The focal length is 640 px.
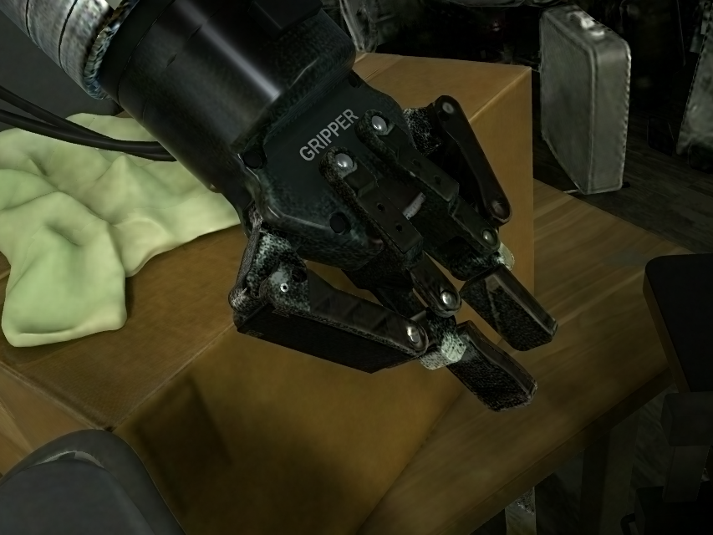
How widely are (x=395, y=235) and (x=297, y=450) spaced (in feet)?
0.83

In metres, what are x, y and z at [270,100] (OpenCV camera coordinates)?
(-0.026, -0.051, 0.195)

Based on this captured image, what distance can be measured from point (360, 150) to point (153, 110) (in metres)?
0.07

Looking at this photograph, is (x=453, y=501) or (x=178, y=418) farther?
(x=453, y=501)

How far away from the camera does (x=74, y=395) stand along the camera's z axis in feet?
1.05

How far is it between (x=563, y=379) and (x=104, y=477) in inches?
19.86

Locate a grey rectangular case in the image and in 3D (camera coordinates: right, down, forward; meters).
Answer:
[579,78], at (0.703, -0.596, 1.986)

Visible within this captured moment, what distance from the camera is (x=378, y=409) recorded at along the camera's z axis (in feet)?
1.62

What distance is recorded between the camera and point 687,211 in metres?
1.97

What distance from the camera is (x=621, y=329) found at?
0.64 m

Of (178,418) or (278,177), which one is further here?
(178,418)

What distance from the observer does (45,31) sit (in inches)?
7.93

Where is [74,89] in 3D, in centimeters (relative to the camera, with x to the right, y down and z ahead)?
(-67.9, -42.9, 156.6)

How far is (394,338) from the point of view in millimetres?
201

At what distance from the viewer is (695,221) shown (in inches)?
75.65

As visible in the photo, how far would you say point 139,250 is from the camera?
0.40m

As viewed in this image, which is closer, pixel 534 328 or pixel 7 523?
pixel 7 523

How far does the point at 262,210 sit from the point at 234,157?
1.9 centimetres
